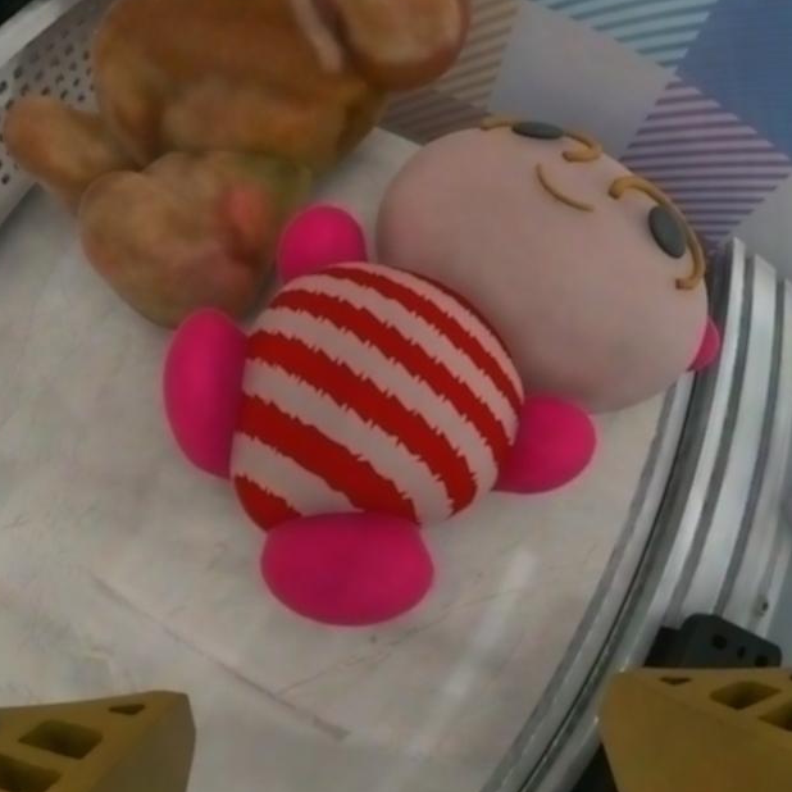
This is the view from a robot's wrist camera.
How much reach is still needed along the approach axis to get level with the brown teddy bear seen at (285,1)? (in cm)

approx. 8.8 centimeters

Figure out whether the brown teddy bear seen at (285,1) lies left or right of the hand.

left

